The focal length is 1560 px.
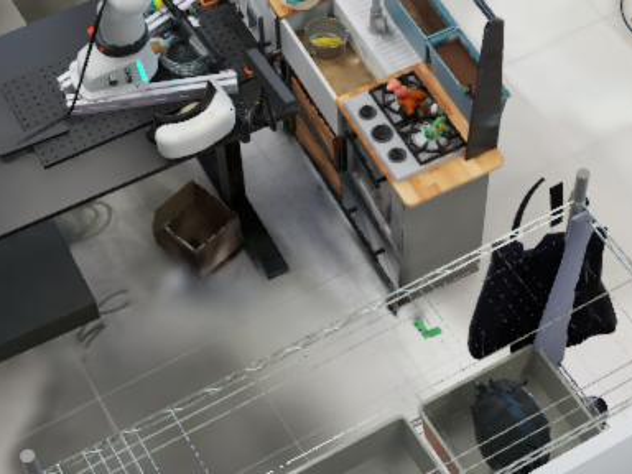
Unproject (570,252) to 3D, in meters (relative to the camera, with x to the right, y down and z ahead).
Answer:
(0.510, 0.031, 3.135)

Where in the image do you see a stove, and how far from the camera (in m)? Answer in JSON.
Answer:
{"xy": [389, 137], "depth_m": 4.029}

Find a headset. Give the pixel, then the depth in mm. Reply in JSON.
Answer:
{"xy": [176, 139], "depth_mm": 3784}

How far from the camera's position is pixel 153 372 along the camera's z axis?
433.7cm

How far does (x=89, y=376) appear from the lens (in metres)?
4.336

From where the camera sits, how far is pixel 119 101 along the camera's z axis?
3900mm

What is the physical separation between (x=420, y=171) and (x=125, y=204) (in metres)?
1.080

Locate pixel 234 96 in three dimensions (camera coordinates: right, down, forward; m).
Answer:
(-0.207, -0.358, 3.957)

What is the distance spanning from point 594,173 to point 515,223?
1577 mm

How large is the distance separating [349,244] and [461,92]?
77.0 cm

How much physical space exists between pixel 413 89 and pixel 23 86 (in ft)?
3.304

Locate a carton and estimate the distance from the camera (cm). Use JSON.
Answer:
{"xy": [198, 234], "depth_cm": 458.7}

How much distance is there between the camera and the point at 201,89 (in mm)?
3911

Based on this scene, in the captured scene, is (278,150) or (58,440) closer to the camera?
(58,440)

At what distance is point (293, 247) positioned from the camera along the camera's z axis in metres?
4.557

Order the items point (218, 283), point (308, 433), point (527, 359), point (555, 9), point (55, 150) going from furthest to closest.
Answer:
point (555, 9)
point (218, 283)
point (308, 433)
point (55, 150)
point (527, 359)

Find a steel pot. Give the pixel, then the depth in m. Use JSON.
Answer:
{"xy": [338, 28], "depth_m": 4.362}

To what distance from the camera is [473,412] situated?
3294mm

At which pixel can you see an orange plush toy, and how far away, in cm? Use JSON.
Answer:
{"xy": [413, 99], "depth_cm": 404.7}

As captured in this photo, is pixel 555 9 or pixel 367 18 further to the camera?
pixel 555 9

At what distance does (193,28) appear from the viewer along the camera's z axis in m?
3.987

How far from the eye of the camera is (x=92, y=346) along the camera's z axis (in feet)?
14.401
